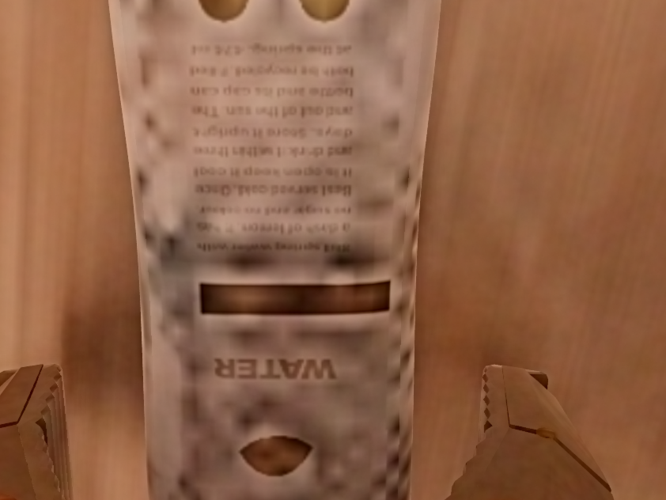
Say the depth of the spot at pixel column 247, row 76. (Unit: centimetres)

about 12.9 centimetres

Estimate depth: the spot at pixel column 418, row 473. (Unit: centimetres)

about 21.9 centimetres

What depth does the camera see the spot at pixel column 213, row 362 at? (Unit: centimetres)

about 14.6 centimetres

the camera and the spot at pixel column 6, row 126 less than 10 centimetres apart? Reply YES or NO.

NO

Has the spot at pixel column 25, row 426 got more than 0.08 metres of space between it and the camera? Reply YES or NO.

YES

